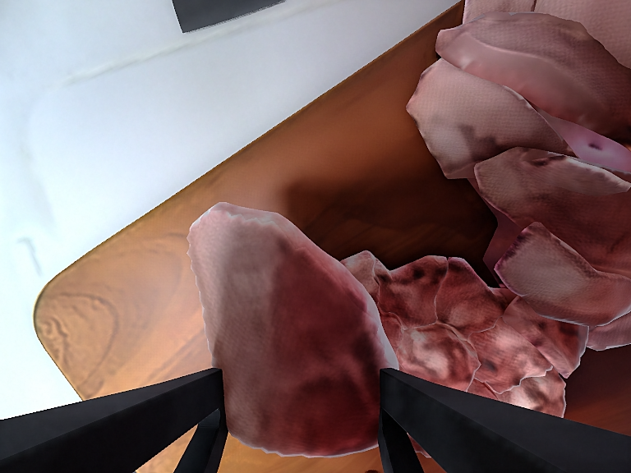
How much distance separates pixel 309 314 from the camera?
73 mm

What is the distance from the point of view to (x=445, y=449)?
1.64 inches

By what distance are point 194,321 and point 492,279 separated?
0.509ft

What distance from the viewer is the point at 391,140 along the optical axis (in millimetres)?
135

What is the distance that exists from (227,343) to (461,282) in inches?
4.29

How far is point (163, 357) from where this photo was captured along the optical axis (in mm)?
141

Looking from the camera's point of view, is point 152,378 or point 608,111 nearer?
point 608,111

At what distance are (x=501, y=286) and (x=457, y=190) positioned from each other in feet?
0.18

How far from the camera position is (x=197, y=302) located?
0.14m

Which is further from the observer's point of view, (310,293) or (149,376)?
(149,376)

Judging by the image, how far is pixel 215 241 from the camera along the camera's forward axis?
7.4 centimetres

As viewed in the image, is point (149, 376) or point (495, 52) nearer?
point (495, 52)

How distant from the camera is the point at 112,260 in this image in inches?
5.42

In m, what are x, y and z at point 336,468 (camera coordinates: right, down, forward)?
(0.011, 0.124, 0.145)

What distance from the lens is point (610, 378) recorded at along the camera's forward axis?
14.4 centimetres

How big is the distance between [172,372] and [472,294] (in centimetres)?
15.6

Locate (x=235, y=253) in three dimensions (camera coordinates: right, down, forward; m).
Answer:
(-0.022, 0.005, 0.073)
